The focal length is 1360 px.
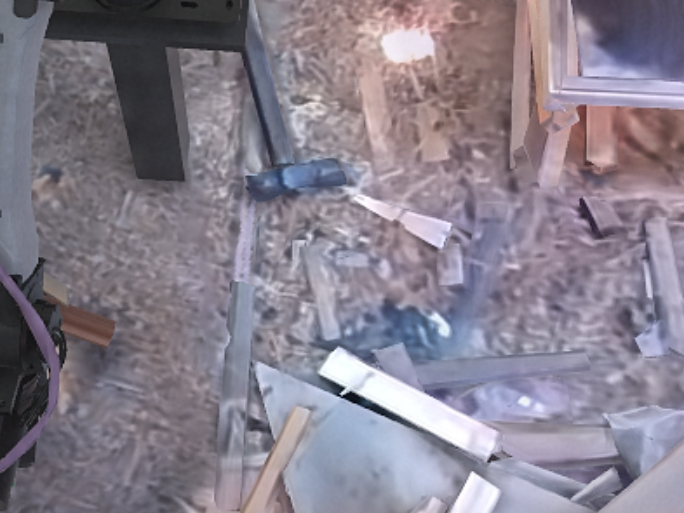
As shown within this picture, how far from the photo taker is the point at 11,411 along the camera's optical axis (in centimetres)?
87.9

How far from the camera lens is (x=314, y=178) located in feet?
5.152

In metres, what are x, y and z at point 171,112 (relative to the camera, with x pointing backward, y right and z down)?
(-1.402, -0.176, -0.149)

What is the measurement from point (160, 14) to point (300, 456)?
0.499m

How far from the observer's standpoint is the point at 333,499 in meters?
1.401

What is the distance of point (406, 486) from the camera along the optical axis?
1403mm

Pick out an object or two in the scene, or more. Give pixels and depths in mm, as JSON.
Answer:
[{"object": "white block", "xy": [361, 374], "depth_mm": 1469}, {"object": "flat grey panel", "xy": [382, 480], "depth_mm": 1408}, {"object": "wedge", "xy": [413, 221], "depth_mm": 1568}, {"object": "hammer", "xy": [275, 138], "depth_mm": 1587}]

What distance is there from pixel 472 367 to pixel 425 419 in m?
0.116

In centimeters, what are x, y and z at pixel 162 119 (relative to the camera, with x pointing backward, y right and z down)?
(-141.8, -18.7, -14.3)

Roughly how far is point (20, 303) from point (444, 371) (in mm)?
758

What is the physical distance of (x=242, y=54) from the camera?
5.373 ft

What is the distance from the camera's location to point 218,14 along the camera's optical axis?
1192 mm

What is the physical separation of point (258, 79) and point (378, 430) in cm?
45.6

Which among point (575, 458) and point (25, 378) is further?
point (575, 458)

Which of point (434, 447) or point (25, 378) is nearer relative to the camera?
point (25, 378)

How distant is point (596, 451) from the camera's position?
4.819ft

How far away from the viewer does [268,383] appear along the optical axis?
4.844ft

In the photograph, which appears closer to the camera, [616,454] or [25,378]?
[25,378]
